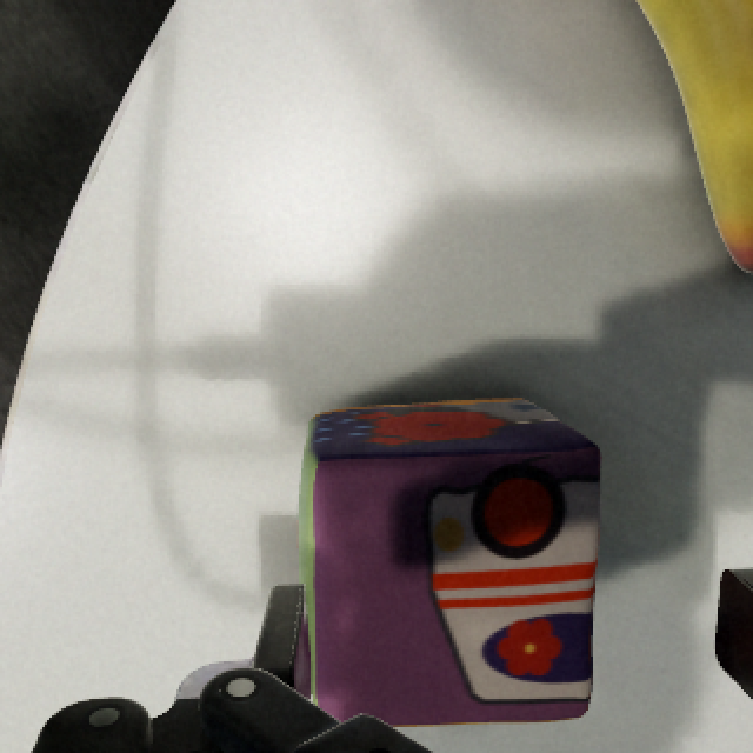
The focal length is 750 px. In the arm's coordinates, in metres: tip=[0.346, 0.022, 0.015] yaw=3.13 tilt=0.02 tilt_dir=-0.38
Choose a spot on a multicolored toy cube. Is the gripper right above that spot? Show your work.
Multicolored toy cube: at (412, 622)
Going straight down, the gripper lands at: (481, 557)
Offset right in the image ≈ -0.018 m
Offset up in the image ≈ -0.016 m
Image right, in the arm's axes = (cos(yaw), sin(yaw)) = (cos(3.13), sin(3.13)) = (-1.000, 0.012)
Image up, in the arm's axes = (-sin(yaw), cos(yaw)) = (-0.012, -1.000)
Move = offset right × image right + offset up × image up = -0.018 × (-1.000, 0.012) + (-0.016) × (-0.012, -1.000) = (0.018, 0.016) m
New position = tip + move = (0.346, 0.022) + (0.018, 0.016) = (0.364, 0.038) m
Length of the move = √(0.018² + 0.016²) = 0.024 m
Lined up (within 0.02 m)? 0.024 ≥ 0.02, so no
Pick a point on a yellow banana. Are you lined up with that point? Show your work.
Yellow banana: at (744, 123)
Going straight down, the gripper lands at: (481, 557)
Offset right in the image ≈ 0.083 m
Offset up in the image ≈ 0.110 m
Image right, in the arm's axes = (cos(yaw), sin(yaw)) = (cos(3.13), sin(3.13)) = (-1.000, 0.012)
Image up, in the arm's axes = (-sin(yaw), cos(yaw)) = (-0.012, -1.000)
Move = offset right × image right + offset up × image up = 0.083 × (-1.000, 0.012) + 0.110 × (-0.012, -1.000) = (-0.084, -0.109) m
New position = tip + move = (0.346, 0.022) + (-0.084, -0.109) = (0.262, -0.087) m
Length of the move = √((-0.084)² + (-0.109)²) = 0.138 m
Lined up (within 0.02 m)? 0.138 ≥ 0.02, so no
